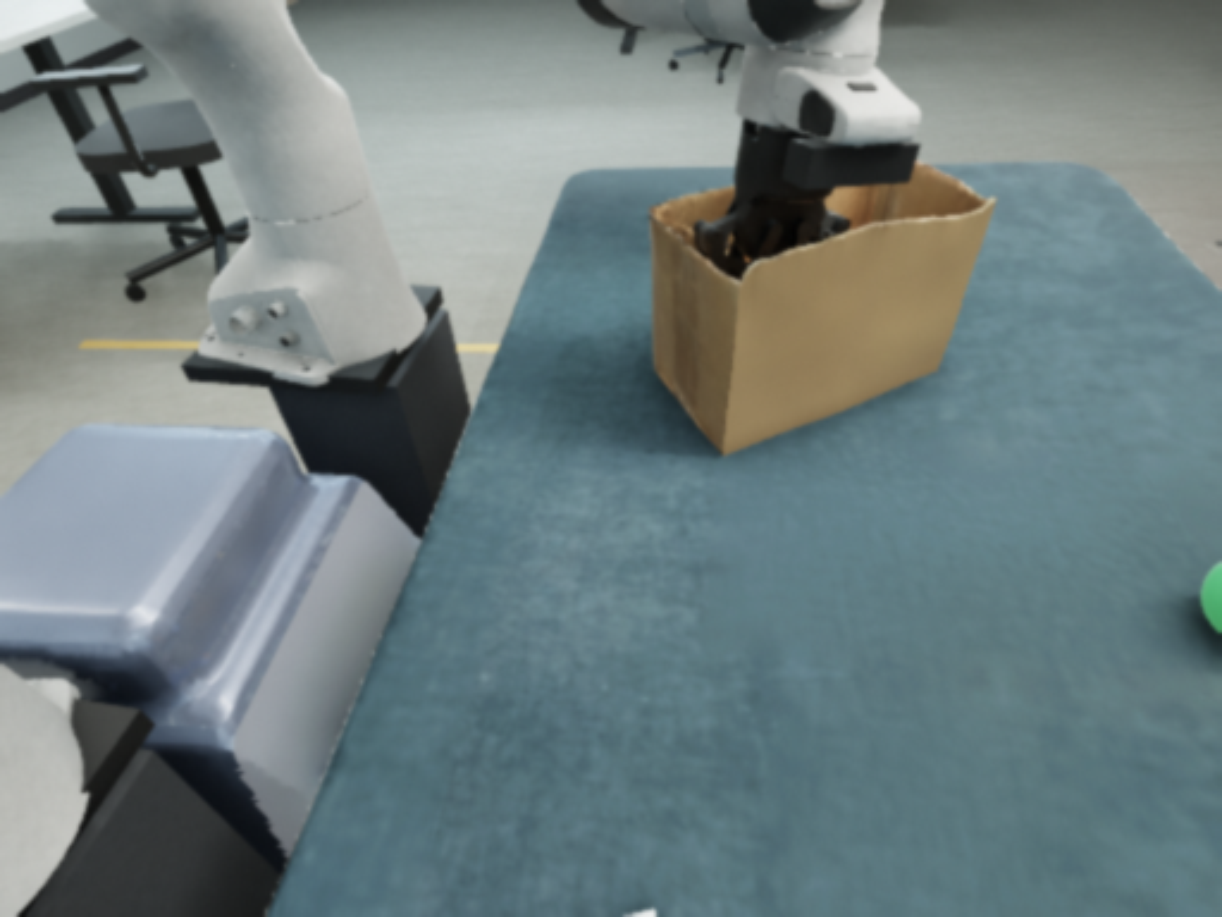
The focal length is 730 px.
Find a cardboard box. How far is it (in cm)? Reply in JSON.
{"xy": [891, 259], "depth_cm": 53.8}
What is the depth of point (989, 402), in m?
0.622
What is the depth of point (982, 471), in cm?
56.2
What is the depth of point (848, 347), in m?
0.577
